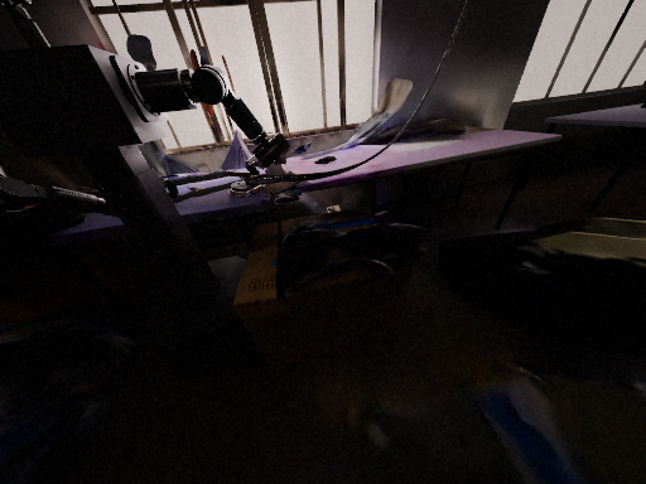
> Which is nearer to the camera, would you say: the spot at pixel (x=54, y=354) or the spot at pixel (x=385, y=136)?
spot at pixel (x=54, y=354)
> what's the real distance the spot at pixel (x=34, y=120) to the cardboard box at pixel (x=287, y=333)
[centimeters] Just the number.
104.9
> Please compute the straight-line distance between the spot at pixel (x=54, y=354) and the spot at pixel (x=188, y=291). [centimeters] Just the number.
78.0
